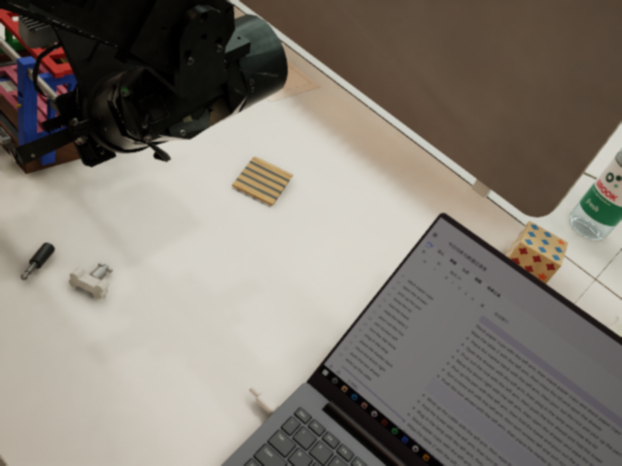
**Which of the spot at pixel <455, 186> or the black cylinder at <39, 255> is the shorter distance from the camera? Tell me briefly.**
The black cylinder at <39, 255> is closest.

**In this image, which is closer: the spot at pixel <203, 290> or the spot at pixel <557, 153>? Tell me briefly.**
The spot at pixel <203, 290> is the nearer one.

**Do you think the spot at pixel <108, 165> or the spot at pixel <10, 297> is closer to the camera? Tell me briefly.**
the spot at pixel <10, 297>

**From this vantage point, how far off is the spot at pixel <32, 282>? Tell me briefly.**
Estimated at 585 mm.

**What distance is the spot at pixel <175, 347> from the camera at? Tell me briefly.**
It's roughly 582 mm from the lens.

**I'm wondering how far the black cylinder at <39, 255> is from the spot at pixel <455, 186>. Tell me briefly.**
They're about 581 mm apart.

